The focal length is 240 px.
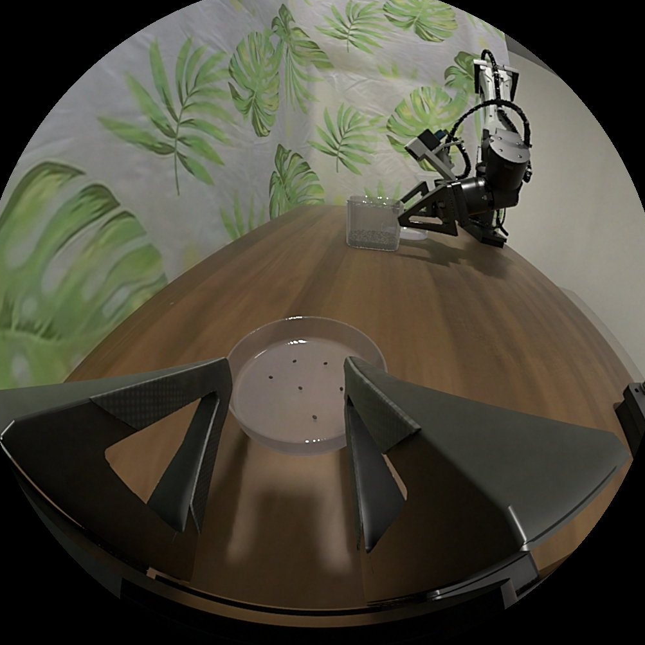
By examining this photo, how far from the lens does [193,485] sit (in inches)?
1.95

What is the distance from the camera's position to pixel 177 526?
3.9cm

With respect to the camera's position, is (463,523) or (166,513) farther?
(166,513)

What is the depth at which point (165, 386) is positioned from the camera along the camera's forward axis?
0.145ft

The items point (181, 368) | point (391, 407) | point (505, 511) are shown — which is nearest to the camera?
point (505, 511)

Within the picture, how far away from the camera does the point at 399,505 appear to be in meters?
0.048

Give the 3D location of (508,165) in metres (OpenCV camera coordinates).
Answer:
(0.224, -0.188, 0.175)

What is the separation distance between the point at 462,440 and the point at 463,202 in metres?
0.330

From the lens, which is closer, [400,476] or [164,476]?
[400,476]

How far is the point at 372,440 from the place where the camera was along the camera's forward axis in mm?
63

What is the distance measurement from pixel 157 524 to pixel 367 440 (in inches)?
2.44

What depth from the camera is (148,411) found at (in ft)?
0.123

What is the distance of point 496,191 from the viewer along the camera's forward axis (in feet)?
0.776

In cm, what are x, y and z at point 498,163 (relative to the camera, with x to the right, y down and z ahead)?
(21.7, -19.5, 18.5)

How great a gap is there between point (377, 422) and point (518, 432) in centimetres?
2.4

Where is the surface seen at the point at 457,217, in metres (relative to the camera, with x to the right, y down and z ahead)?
(0.170, -0.132, 0.242)

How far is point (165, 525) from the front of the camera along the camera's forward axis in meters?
0.033

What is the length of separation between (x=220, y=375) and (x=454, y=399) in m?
0.071

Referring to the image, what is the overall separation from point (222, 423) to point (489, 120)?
0.507 meters

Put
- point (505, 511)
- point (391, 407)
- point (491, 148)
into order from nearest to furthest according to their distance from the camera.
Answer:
point (505, 511), point (391, 407), point (491, 148)

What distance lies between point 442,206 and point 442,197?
0.54 inches

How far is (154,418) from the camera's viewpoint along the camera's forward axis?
3.9 centimetres

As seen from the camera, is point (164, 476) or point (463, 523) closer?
point (463, 523)
